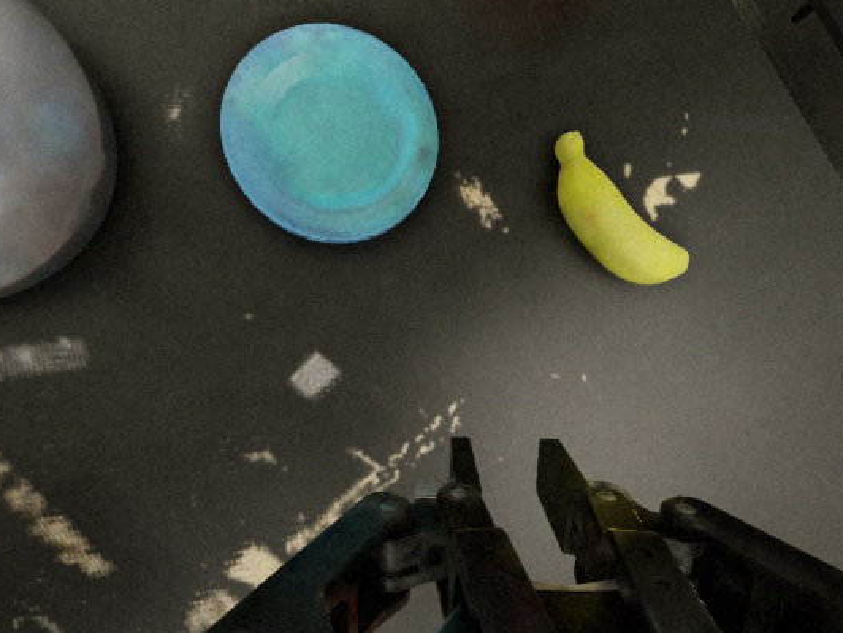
hand lateral shift for the blue plate at x=360, y=115 (inches) ... left 2.3
the spot at x=5, y=465 relative to gripper (inches) ... left 8.6, down 0.8, forward 1.6
delta to the spot at x=639, y=470 (gripper frame) (inches) ... right 3.7, down 1.9, forward 3.2
lateral gap from the jaws to the yellow banana toy at x=585, y=195 (inches) ... right 2.0
TCP advance needed to reach the yellow banana toy at x=585, y=195 (inches) ... 3.2
fingertips to the blue plate at x=360, y=115 along approach axis (inches) ... 3.5
